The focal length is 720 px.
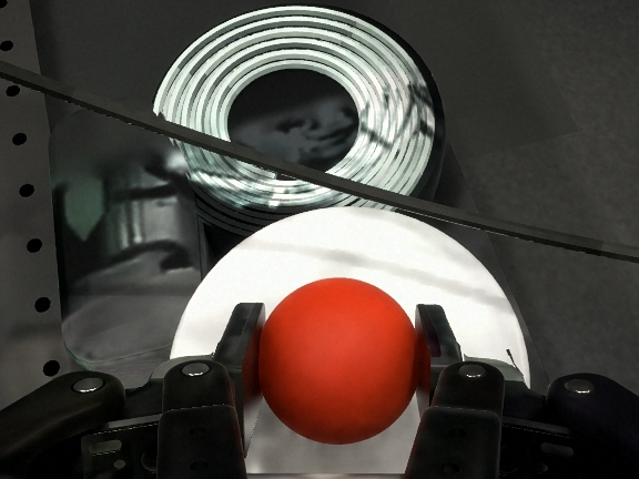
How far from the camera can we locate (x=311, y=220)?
0.228 meters

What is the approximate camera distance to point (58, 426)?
0.121 m

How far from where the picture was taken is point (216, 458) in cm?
10.0

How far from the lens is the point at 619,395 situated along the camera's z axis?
124mm

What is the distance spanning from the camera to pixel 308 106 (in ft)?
0.937

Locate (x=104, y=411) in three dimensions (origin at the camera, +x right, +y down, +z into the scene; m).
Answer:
(-0.037, 0.030, 0.127)

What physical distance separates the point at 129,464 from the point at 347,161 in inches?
6.36

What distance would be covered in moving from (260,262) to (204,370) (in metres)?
0.090

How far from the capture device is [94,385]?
131 mm

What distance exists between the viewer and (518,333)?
8.27 inches

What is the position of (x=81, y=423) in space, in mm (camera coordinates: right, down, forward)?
(-40, 31, 124)

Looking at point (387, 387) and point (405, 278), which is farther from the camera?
point (405, 278)

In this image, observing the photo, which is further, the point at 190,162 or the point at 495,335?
the point at 190,162

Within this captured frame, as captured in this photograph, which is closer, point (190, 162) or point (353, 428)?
point (353, 428)

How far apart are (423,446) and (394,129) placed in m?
0.188

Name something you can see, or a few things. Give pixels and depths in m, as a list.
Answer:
- red ball [358, 333]: 0.158 m

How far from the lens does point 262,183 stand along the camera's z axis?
10.55 inches
